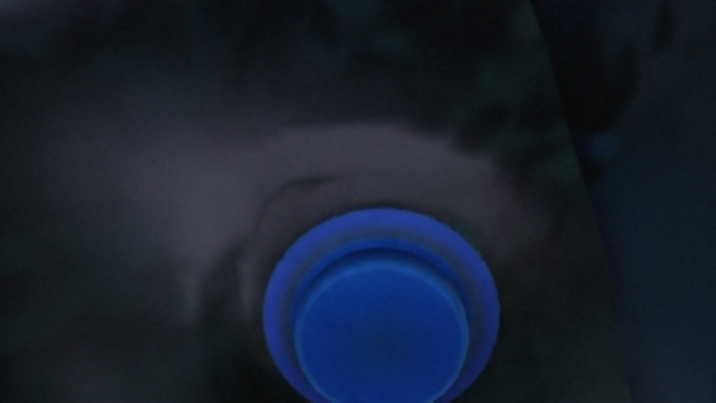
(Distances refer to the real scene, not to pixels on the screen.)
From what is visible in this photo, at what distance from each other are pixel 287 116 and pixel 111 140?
35mm

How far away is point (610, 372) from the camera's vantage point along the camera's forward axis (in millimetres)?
175

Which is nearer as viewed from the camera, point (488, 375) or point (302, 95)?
point (302, 95)

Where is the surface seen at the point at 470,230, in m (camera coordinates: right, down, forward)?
(0.024, 0.006, 0.169)

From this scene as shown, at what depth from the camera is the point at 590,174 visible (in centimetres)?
16.5

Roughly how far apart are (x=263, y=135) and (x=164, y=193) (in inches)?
0.94

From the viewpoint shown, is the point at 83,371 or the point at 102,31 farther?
the point at 83,371

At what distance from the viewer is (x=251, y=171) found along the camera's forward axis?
0.529 ft

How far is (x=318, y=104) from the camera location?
0.156 metres

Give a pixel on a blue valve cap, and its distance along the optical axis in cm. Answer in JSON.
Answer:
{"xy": [368, 297], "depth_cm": 16.1}

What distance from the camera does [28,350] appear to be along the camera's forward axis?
168 mm

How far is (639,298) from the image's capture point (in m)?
0.171

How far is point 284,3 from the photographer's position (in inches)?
5.81

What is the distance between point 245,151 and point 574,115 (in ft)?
0.221

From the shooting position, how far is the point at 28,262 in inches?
6.38

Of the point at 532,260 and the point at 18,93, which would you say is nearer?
the point at 18,93

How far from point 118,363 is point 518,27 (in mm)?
110

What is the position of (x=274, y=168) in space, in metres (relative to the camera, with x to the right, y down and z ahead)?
(-0.017, -0.007, 0.162)
